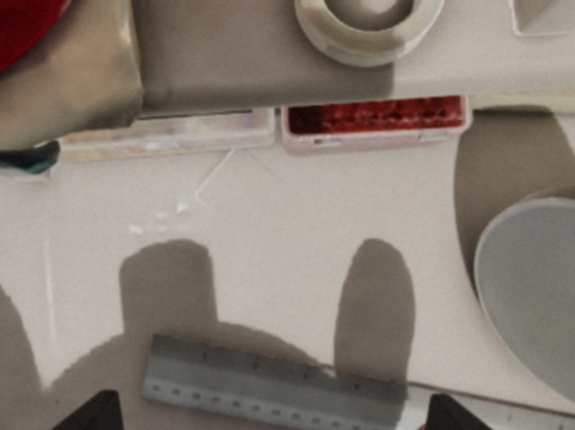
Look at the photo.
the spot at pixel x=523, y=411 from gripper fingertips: 8.5 inches.
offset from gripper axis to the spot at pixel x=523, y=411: 4.8 inches right, then 4.8 inches down.
